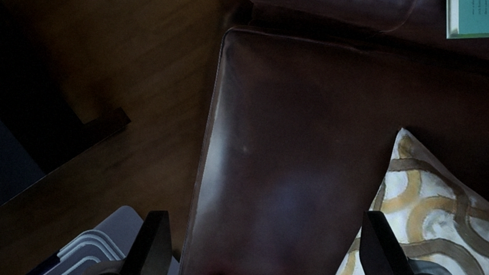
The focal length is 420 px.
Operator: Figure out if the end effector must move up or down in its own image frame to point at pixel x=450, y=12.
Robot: up
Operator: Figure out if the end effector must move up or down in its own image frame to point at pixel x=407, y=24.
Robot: up
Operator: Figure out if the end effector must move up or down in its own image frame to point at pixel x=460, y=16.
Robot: up
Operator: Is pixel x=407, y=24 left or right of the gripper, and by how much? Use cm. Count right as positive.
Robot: 17.7
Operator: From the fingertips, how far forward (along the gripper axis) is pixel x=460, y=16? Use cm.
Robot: 31.7
